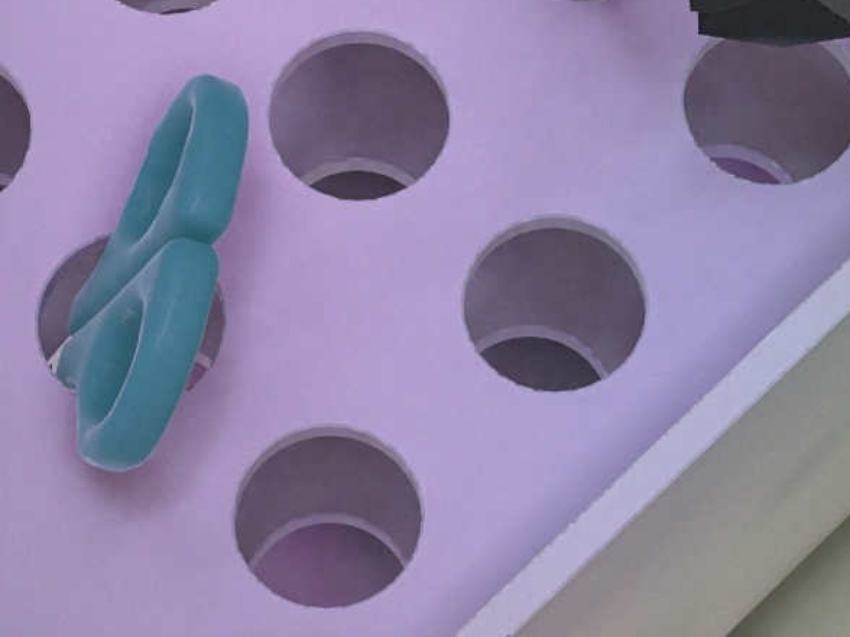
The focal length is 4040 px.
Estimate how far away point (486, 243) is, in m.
0.568
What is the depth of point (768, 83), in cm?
65.8
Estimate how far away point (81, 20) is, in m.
0.575
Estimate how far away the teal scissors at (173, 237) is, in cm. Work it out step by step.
Real span: about 5.3 cm
Endpoints: (82, 456), (237, 86)
Span in pixels = sqrt((237 - 82)^2 + (456 - 86)^2) = 401 px
Distance from the camera = focal length * real span / span in pixels = 4040 * 5.3 / 401 = 53.4 cm
